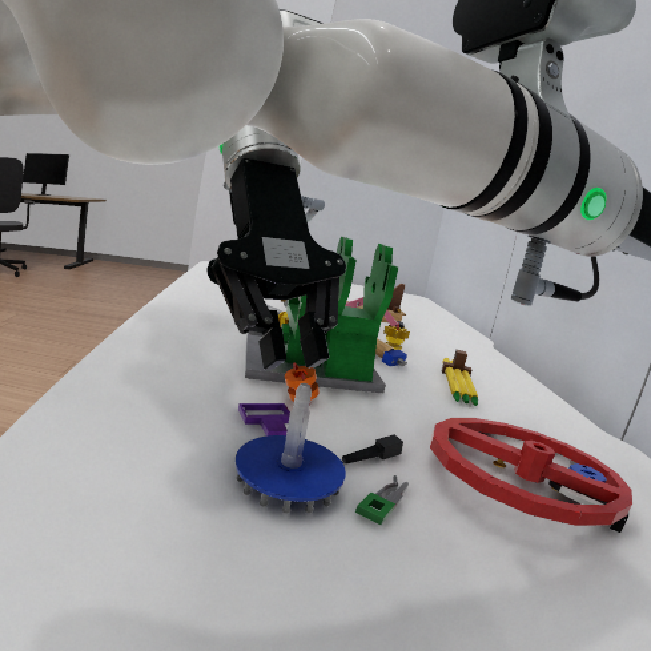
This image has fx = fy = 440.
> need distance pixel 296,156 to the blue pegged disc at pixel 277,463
21.2 centimeters
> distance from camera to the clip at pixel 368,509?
24.3 centimeters
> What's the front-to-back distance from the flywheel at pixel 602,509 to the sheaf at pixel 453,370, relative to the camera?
30.4 centimeters
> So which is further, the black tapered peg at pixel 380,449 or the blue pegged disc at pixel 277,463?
the black tapered peg
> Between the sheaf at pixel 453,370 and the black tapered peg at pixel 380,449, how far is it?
25.2 centimeters
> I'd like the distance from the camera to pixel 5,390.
155.2 centimeters
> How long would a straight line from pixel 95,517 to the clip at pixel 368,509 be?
15.6 centimeters
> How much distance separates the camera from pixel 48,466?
22.0 centimeters
